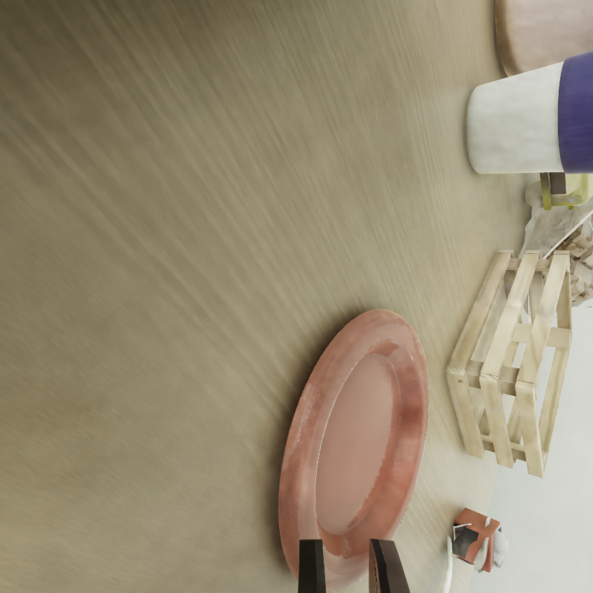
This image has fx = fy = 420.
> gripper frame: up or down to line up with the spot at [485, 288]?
Up.
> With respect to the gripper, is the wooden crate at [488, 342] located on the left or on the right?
Right.
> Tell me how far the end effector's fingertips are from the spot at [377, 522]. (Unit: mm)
119 mm.
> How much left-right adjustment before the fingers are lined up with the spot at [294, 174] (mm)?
17 mm left.
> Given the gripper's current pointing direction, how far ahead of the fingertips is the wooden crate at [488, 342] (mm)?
269 mm.
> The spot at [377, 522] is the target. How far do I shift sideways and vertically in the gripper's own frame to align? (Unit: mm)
27 mm right, 56 mm down.
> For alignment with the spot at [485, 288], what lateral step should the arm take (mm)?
146 mm right.
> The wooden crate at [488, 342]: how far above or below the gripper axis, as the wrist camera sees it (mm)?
4 mm up.
